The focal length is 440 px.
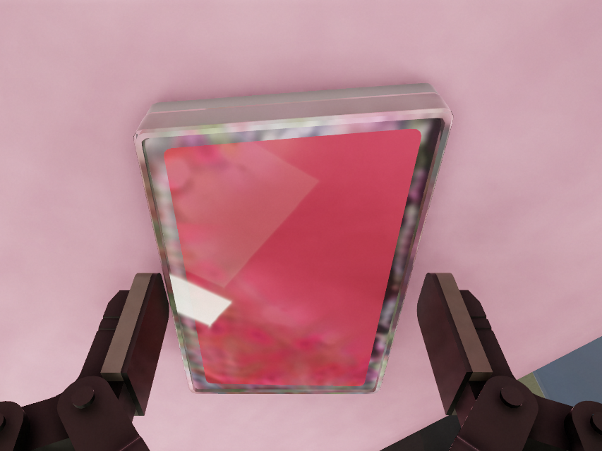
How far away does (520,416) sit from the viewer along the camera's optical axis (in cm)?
10.2

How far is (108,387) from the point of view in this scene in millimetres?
104

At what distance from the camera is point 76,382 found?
10.4cm

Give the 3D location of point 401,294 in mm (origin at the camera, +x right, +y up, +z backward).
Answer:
(33, -23, -147)

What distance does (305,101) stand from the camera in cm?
11.3

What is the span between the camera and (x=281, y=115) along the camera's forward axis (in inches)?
4.24

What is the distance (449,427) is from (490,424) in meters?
0.34

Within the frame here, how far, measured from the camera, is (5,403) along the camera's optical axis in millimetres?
100

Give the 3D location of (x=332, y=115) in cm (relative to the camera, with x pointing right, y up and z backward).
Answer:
(0.8, 2.7, -10.6)

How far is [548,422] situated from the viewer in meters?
0.11

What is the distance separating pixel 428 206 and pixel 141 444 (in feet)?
0.30

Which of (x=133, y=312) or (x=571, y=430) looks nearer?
(x=571, y=430)

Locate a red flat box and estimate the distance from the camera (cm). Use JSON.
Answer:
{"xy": [358, 94], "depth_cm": 11.5}

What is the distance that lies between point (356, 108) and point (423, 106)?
0.052 feet

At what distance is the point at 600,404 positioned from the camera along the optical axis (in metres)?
0.10

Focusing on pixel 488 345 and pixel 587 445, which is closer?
pixel 587 445

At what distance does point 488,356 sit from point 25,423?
116 mm
